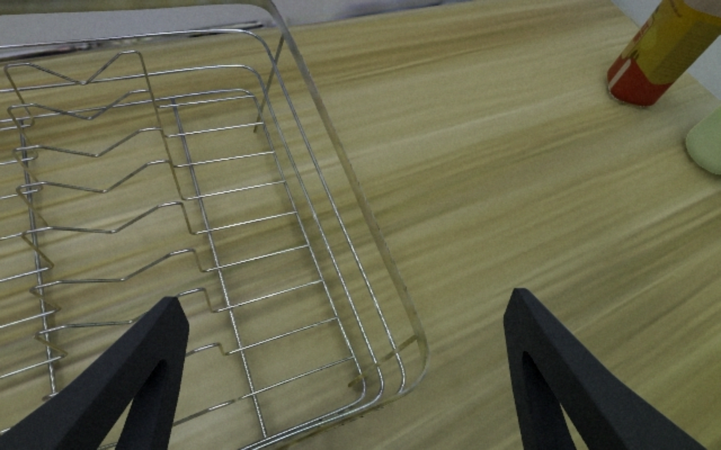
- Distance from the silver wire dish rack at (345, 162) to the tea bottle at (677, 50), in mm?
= 421
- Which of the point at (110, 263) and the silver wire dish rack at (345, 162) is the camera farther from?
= point at (110, 263)
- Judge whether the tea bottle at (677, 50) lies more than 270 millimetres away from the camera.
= Yes
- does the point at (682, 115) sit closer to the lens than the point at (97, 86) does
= No
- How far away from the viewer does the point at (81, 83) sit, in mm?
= 320
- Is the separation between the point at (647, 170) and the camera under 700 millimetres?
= Yes
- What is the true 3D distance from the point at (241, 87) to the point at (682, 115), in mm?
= 519
